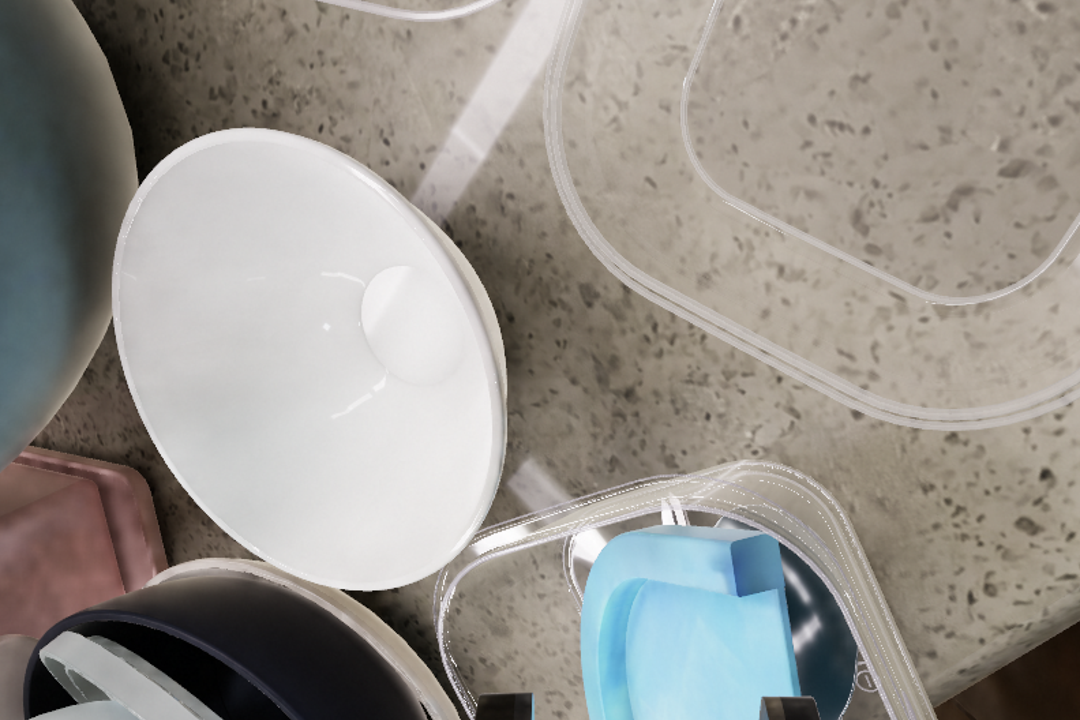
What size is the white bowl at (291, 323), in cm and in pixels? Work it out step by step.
True size ≈ 12.8 cm
Edges: (139, 186), (479, 527)
Apparent size = √((479 - 139)² + (527 - 186)²) = 482 px
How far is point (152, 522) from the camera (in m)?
0.376
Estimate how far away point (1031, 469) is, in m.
0.229
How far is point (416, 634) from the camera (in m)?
0.344
